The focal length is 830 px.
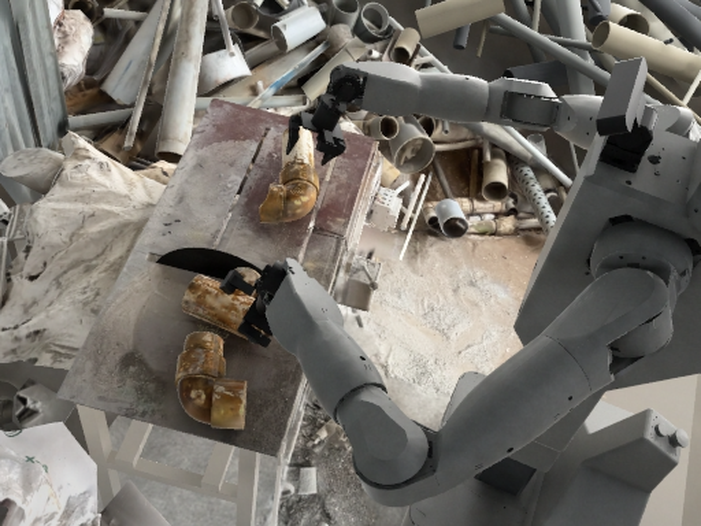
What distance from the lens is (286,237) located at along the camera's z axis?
1927mm

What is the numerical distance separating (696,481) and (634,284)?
1490 millimetres

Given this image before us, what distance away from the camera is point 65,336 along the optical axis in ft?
6.33

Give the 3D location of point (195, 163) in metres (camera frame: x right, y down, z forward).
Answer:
(-0.381, -0.243, 2.040)

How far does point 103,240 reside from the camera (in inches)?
79.39

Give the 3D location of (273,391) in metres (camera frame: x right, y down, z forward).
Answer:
(-0.155, 0.257, 1.669)

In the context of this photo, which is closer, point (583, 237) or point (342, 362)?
point (342, 362)

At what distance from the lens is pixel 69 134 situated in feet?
7.24

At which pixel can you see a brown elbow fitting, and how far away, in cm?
[197, 400], 154.6 cm

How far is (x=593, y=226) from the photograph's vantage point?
1.35 metres

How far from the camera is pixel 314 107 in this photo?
3139 mm

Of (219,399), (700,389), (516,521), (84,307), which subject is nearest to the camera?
(219,399)

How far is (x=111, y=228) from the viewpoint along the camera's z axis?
79.60 inches

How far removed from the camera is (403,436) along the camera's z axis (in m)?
1.17

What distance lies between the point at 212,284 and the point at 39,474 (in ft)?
1.63

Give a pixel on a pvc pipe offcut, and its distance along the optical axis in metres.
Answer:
(418, 154), 3.166 metres

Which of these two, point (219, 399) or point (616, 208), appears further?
point (219, 399)

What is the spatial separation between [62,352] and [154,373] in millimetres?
366

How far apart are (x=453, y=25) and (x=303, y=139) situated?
1.40 metres
